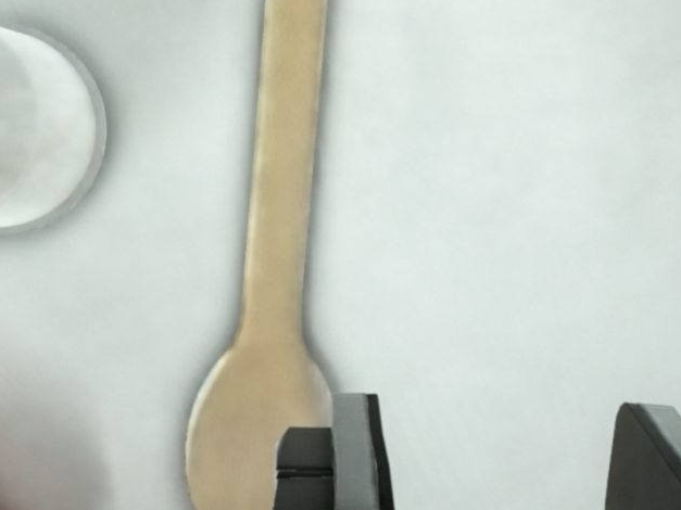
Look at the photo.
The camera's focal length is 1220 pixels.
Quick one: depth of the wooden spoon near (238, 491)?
27.0 cm, roughly.

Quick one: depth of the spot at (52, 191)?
24.7 cm, roughly.

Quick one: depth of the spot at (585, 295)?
27.4 cm, roughly.

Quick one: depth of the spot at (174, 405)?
27.1 cm, roughly.

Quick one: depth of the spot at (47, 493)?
27.1 cm, roughly.

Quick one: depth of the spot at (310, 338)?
27.2 cm, roughly.

